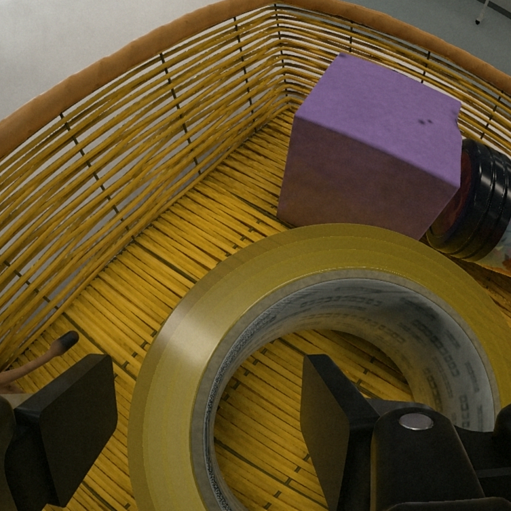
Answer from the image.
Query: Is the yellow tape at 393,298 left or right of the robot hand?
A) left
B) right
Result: B
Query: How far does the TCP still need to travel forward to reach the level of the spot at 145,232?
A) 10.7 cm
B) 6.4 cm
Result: B
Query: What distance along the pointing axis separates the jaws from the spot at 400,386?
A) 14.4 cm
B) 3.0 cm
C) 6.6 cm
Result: B
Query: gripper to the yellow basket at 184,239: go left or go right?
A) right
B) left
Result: B
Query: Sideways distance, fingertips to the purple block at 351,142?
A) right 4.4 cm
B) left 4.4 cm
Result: A
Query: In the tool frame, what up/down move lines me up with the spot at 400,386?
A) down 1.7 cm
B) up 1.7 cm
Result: A
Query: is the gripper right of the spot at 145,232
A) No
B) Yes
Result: B
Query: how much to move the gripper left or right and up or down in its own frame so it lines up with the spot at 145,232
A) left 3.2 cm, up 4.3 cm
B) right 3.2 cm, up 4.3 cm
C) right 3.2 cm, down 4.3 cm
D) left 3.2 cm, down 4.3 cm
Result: A
